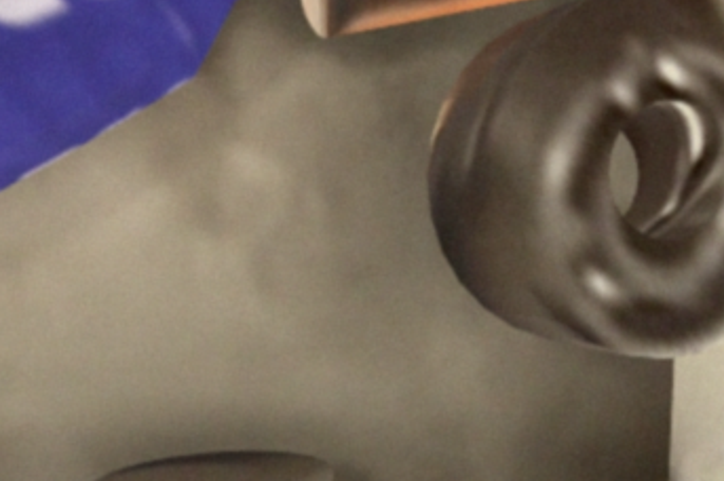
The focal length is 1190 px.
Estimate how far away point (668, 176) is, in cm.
17.1
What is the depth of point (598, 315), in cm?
15.4
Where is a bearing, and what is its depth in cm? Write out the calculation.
Location: (547, 148)
Endpoints: (572, 2), (703, 352)
Apparent size = √((703 − 572)² + (352 − 2)²) = 374 px
Actual size ≈ 4.9 cm
Depth = focal length × actual size / apparent size = 1190 × 4.9 / 374 = 15.6 cm
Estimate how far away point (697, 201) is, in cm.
16.2
